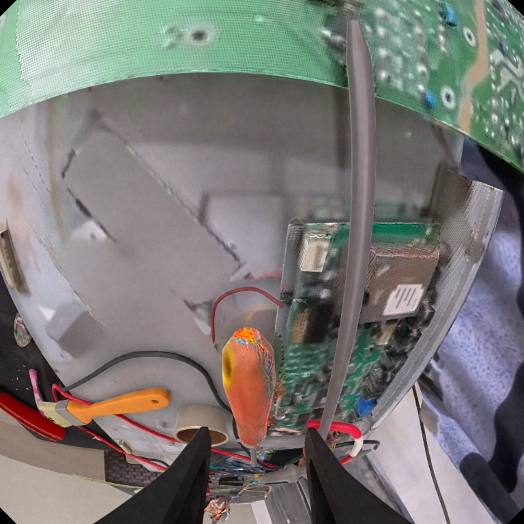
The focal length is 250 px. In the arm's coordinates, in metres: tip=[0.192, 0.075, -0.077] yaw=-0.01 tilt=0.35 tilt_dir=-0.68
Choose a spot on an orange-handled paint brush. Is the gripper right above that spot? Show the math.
Orange-handled paint brush: at (67, 415)
Spot straight below the gripper: (250, 411)
Offset right in the picture ≈ -0.173 m
Offset up in the picture ≈ -0.085 m
Picture right, in the arm's axes = (cos(yaw), sin(yaw)) = (cos(-0.01), sin(-0.01)) = (1.000, -0.010)
Picture up, in the arm's axes = (-sin(yaw), cos(yaw)) = (0.010, 1.000)
Move = offset right * picture right + offset up * picture up = -0.173 * (1.000, -0.010) + (-0.085) * (0.010, 1.000) = (-0.174, -0.083) m
Target = tip + move = (0.192, 0.075) + (-0.174, -0.083) = (0.018, -0.008) m
Distance to move = sqrt((-0.174)^2 + (-0.083)^2) = 0.193 m
Lined up (within 0.02 m)? 0.193 >= 0.02, so no
